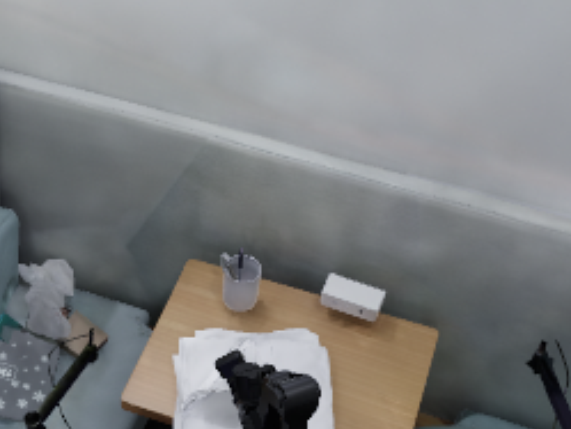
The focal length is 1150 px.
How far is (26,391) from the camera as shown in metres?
2.897

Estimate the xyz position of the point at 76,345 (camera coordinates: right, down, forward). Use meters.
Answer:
(-0.554, 0.348, 3.011)

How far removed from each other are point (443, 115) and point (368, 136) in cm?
18.9

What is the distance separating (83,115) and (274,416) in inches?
40.04

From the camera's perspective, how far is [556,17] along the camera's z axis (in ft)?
7.894

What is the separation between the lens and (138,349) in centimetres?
306.7

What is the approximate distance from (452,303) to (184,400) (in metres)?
0.750

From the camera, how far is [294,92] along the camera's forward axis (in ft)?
8.871

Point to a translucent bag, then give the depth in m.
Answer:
(44, 297), 2.997 m

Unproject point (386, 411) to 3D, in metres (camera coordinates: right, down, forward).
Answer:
(0.229, 0.452, 2.664)

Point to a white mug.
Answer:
[232, 292]

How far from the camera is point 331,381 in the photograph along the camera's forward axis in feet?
8.878

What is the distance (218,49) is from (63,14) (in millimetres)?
396

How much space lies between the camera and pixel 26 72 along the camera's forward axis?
289.2cm

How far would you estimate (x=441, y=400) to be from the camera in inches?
123.92

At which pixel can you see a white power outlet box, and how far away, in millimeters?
(345, 299), 2782 millimeters

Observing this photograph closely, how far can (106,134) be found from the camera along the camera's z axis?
2.883 meters
